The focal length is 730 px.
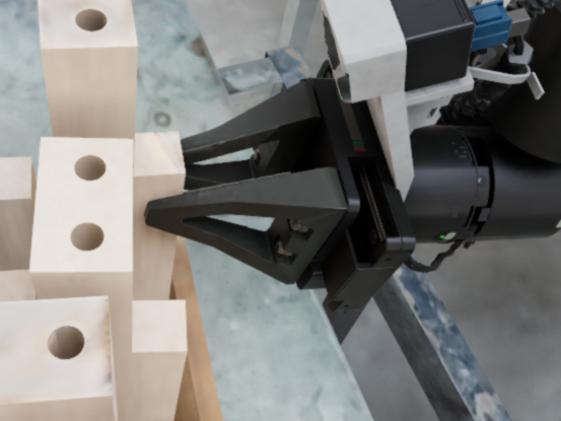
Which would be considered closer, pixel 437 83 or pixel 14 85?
pixel 437 83

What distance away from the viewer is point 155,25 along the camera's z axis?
794mm

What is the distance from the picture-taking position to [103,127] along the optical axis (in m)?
0.247

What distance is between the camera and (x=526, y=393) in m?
1.482

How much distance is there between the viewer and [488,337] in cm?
153.6

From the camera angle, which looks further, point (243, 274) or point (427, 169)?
point (243, 274)

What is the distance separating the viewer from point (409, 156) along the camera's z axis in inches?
11.39

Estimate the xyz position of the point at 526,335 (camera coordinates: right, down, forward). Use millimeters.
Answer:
(516, 263, 1554)

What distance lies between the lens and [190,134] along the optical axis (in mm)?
722

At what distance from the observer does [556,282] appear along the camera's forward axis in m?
1.640

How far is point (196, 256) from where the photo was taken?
0.650 m

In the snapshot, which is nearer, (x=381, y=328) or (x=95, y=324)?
(x=95, y=324)

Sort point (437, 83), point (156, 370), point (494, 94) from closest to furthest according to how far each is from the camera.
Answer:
1. point (437, 83)
2. point (156, 370)
3. point (494, 94)

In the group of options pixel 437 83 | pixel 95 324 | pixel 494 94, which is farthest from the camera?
pixel 494 94

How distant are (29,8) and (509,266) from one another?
1.215 metres

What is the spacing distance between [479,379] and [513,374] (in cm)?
89.7

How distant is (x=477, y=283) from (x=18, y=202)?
1424 millimetres

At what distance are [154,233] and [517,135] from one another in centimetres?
16.5

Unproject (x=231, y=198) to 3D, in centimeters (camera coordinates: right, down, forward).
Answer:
(-2.0, -0.5, 29.4)

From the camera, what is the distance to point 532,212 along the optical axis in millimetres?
349

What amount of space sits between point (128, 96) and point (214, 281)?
1.365 feet

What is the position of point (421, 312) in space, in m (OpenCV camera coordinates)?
(0.134, 0.098, 0.698)

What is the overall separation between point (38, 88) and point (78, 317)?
0.582m
